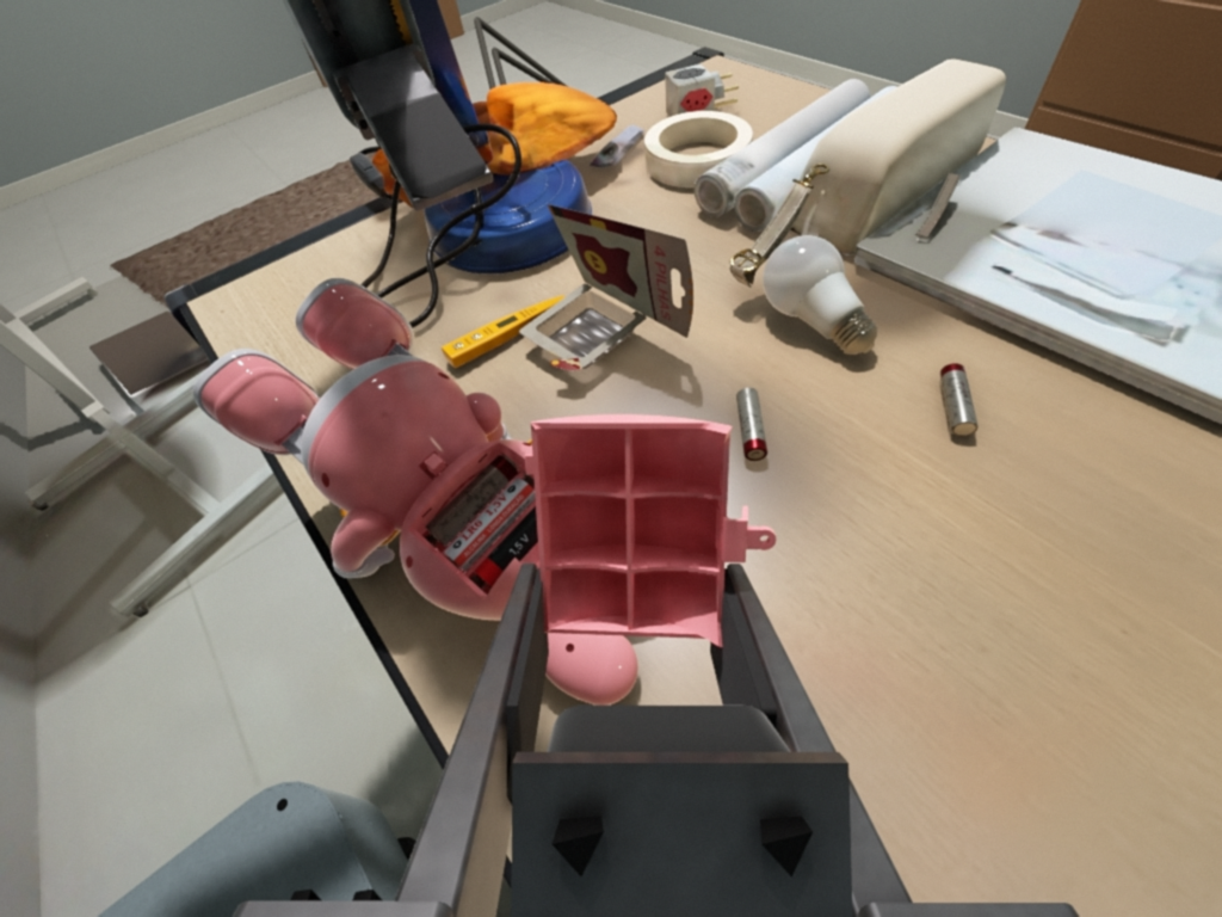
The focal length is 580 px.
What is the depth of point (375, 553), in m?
0.320
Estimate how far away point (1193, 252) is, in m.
0.396
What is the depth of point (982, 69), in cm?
47.5
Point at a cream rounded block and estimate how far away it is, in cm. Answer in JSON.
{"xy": [863, 184], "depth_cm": 43.2}
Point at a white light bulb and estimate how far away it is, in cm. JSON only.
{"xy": [798, 264], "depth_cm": 38.6}
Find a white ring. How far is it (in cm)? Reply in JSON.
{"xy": [666, 135], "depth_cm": 58.2}
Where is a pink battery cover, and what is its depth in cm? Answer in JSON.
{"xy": [639, 509], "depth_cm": 16.0}
